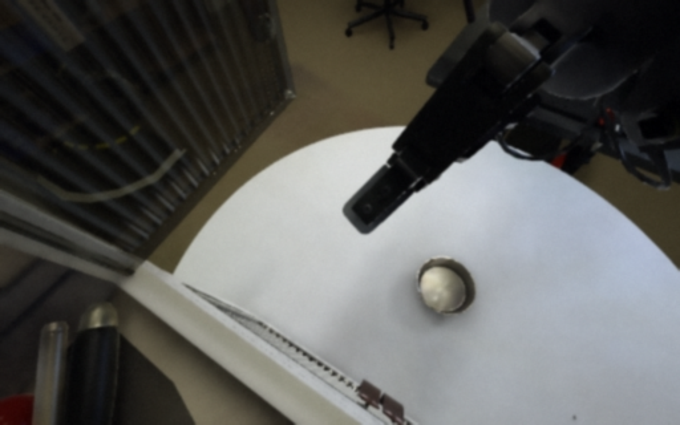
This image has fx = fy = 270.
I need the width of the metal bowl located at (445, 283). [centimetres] 9cm
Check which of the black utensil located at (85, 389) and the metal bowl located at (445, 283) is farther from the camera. The metal bowl
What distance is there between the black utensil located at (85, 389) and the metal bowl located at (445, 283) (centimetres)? 46cm
